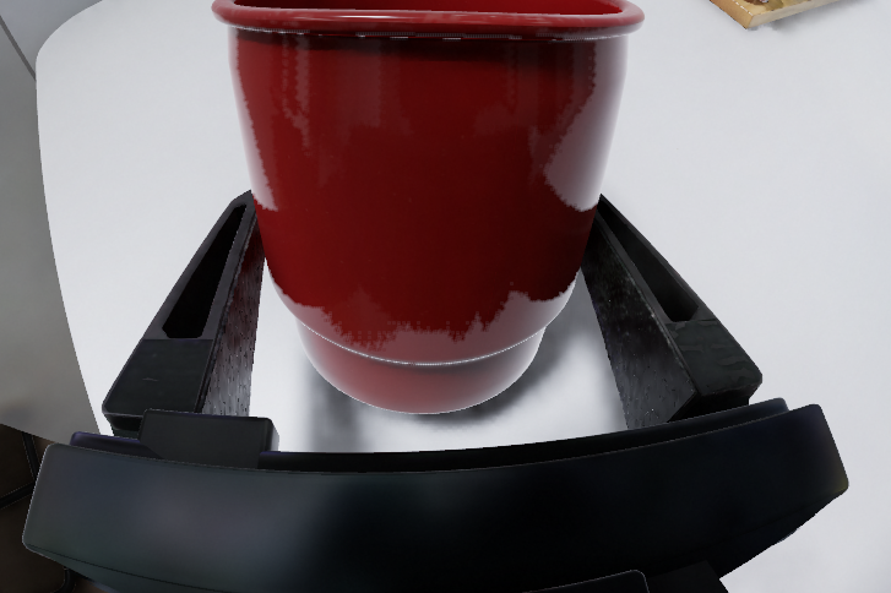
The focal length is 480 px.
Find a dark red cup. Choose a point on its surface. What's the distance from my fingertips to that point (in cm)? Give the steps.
Where the fingertips would meet: pixel (421, 193), depth ≈ 12.2 cm
Dark red cup: pixel (439, 246), depth ≈ 7.2 cm
Forward = object depth - fingertip depth = 7.2 - 12.2 = -5.0 cm
Right of the fingertips ≈ -0.2 cm
Down from the fingertips ≈ 1.3 cm
Straight-line distance = sqrt(forward^2 + right^2 + down^2) = sqrt((-5.0)^2 + (-0.2)^2 + 1.3^2) = 5.2 cm
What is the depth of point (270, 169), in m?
0.078
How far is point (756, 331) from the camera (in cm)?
13.7
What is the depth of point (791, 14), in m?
0.250
